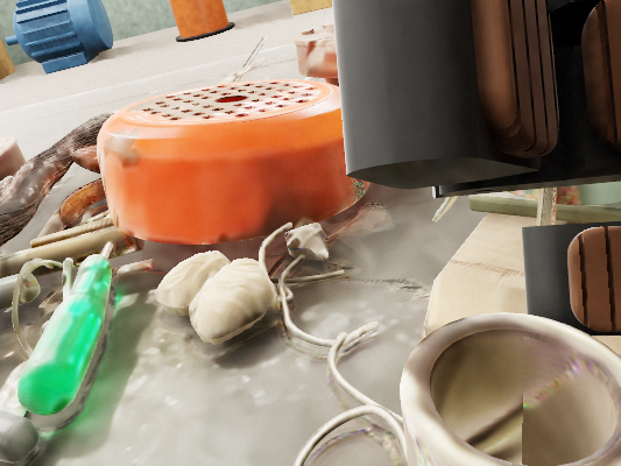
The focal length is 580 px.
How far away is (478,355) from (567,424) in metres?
0.019

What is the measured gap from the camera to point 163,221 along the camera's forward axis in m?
0.275

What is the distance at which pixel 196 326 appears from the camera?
227 millimetres

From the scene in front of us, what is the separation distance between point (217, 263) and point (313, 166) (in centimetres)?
6.8

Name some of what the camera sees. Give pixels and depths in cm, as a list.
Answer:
- green screwdriver (56,383): 20.5 cm
- orange fan cover (199,173): 26.0 cm

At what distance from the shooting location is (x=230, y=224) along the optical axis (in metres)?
0.270

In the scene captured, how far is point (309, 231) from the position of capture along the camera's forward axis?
269 millimetres

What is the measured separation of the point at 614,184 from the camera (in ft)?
0.543

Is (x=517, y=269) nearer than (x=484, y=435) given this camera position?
No

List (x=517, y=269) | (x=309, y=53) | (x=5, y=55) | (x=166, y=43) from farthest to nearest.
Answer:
(x=5, y=55) > (x=166, y=43) > (x=309, y=53) > (x=517, y=269)

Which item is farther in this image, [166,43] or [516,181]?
[166,43]

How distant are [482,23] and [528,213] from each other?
0.210 m

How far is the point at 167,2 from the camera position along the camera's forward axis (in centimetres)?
138.1

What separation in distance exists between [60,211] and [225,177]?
17.9 cm

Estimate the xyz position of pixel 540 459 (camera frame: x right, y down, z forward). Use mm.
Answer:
(42, 42, 106)

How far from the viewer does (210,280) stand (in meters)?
0.235

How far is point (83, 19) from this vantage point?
111.7 cm

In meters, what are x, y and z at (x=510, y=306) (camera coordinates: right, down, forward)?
(0.068, 0.025, 0.195)
